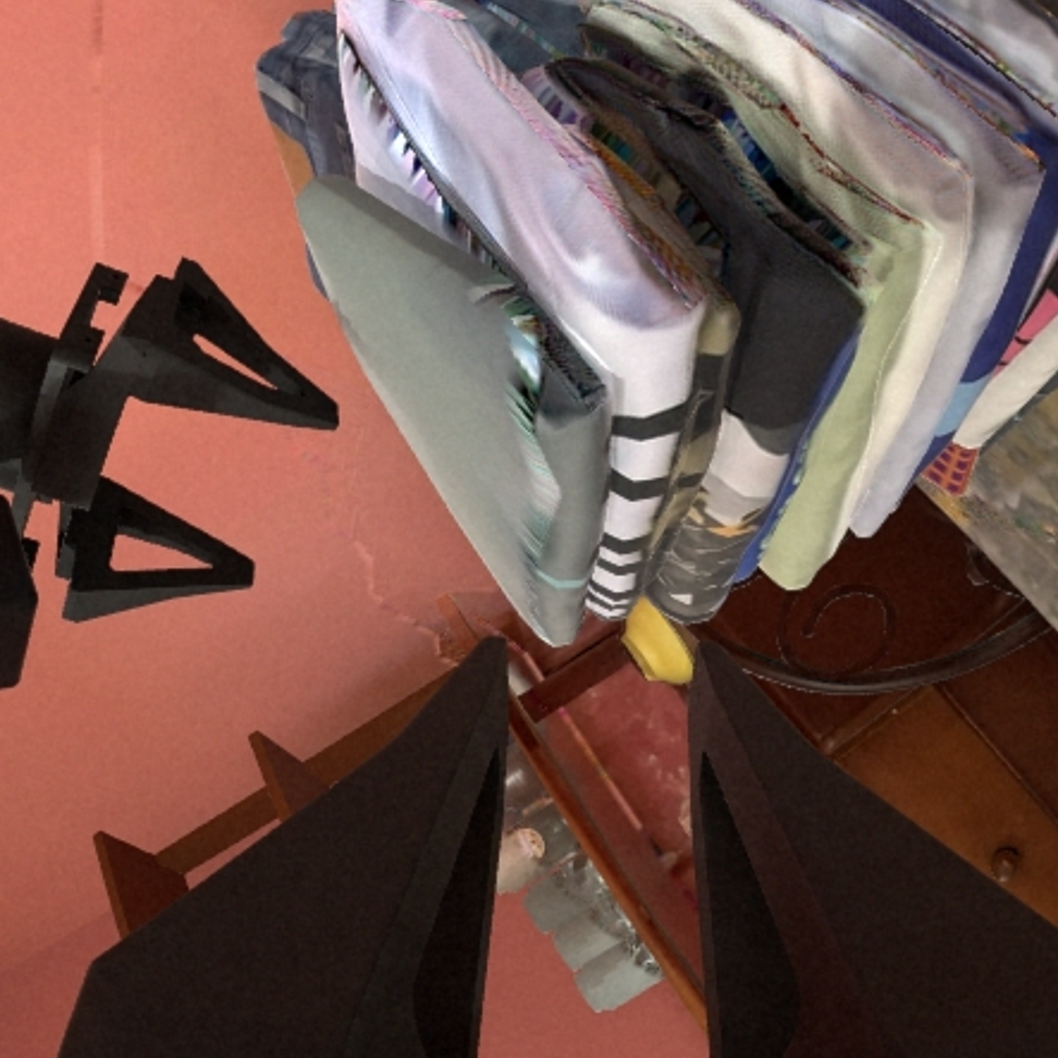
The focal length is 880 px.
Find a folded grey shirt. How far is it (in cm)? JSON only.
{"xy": [533, 519], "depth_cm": 26.5}
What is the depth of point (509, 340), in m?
0.20
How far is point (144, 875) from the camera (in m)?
1.37
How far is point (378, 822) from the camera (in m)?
0.07
